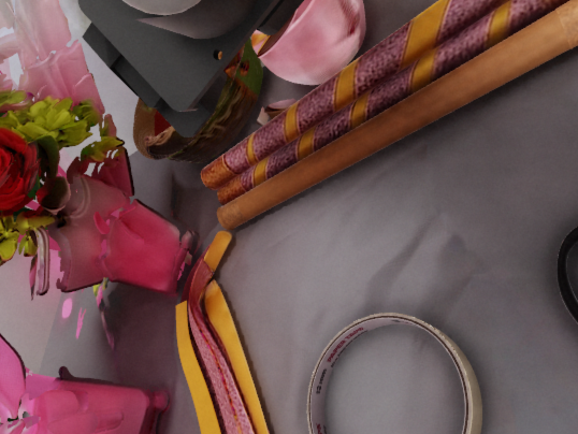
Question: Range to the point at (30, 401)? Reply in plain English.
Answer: Approximately 24.6 centimetres.

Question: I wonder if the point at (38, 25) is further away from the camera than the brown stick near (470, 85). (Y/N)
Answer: Y

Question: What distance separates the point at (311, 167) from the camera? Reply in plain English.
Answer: Close to 27.0 centimetres.

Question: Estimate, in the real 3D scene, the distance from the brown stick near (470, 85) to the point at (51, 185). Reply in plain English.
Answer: About 24.6 centimetres.

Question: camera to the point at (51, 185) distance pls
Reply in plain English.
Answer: About 27.6 centimetres.

